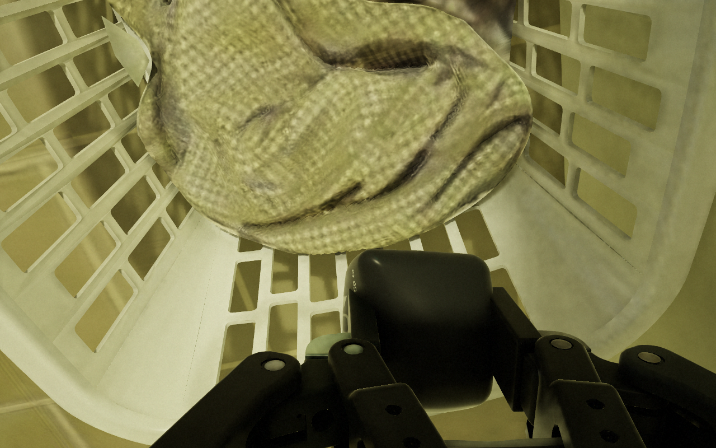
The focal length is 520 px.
three-part end effector move to the checked cloth @ column 349, row 96 = left: 0.019 m, up: 0.061 m and forward: 0.244 m
the white laundry basket @ column 191, row 325 left or right of hand = left
Cam view up-or-down from the tool axis for the white laundry basket @ column 191, row 325 = down
the white laundry basket @ column 191, row 325 observed depth = 0.403 m
